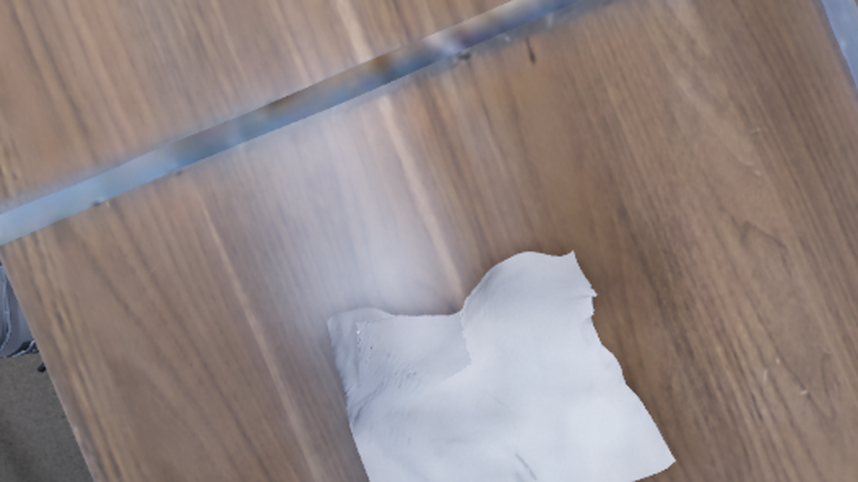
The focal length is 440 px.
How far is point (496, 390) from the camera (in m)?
0.234
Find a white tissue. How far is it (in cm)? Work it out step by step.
Position in the image: (556, 400)
Edge pixels: (357, 448), (610, 352)
Apparent size = sqrt((610 - 357)^2 + (448 - 352)^2) = 271 px
Actual size: about 14.0 cm
Distance from the camera = focal length * actual size / apparent size = 440 * 14.0 / 271 = 22.7 cm
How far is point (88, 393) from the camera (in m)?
0.234
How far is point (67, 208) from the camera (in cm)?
23.3
